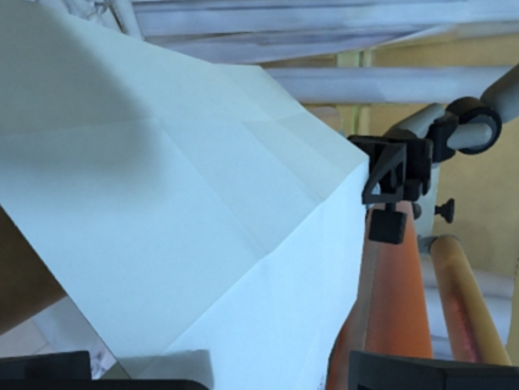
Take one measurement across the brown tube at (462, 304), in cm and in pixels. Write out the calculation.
Real span: about 9.2 cm
Edges: (443, 313), (482, 297)
Apparent span = sqrt((482 - 443)^2 + (313 - 297)^2) = 42 px
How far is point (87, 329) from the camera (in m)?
1.614
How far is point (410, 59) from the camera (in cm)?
165.6
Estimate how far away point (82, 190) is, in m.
0.179
